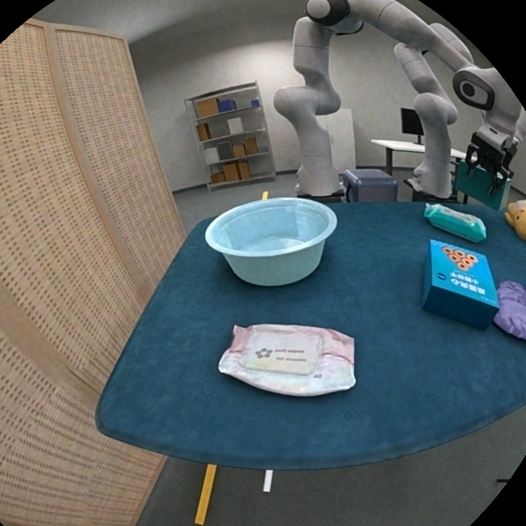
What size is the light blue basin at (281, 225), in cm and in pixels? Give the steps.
True span ≈ 20.7 cm
Edge pixels: (207, 241), (324, 241)
Span in pixels = 324 - 207 = 117 px
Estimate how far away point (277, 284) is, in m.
0.415
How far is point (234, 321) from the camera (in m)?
0.377
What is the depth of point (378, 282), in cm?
36.7
